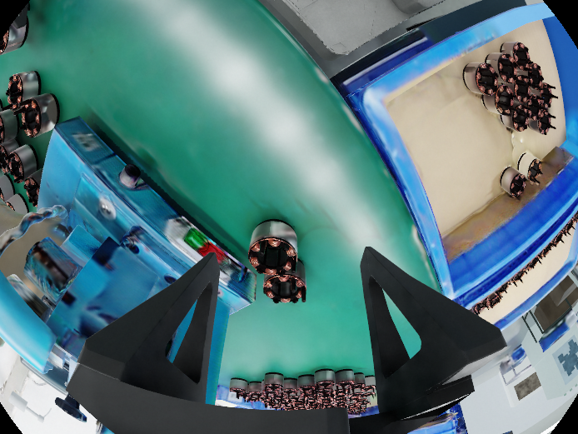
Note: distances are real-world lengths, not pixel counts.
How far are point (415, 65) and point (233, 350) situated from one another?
529 mm

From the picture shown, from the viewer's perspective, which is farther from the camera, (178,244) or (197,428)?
(178,244)

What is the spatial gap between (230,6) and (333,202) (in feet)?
0.682

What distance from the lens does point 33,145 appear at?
6.96 inches

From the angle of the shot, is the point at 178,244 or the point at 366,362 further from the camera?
the point at 366,362

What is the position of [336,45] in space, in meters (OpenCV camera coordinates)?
(0.137, -0.488, 0.530)

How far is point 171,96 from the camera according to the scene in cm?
17.3

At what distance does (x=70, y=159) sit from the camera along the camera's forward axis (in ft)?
0.464

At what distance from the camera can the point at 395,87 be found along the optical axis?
0.165m

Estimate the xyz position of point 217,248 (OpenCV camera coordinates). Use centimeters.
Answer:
(-7.1, 3.2, 22.5)

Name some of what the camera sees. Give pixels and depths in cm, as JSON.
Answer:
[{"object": "blue bin", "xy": [416, 202], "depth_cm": 22.3}, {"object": "wound stators", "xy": [511, 118], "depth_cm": 22.7}, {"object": "copper wound stator", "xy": [30, 165], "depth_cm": 17.4}]

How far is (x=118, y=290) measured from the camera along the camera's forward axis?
14.6 cm

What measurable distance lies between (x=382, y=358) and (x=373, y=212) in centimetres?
17.5

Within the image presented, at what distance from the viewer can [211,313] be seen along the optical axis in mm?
100

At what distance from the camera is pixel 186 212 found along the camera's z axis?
0.239 m

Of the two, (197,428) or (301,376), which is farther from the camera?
(301,376)

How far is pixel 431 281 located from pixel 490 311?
14.10 inches

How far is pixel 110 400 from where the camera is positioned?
31mm
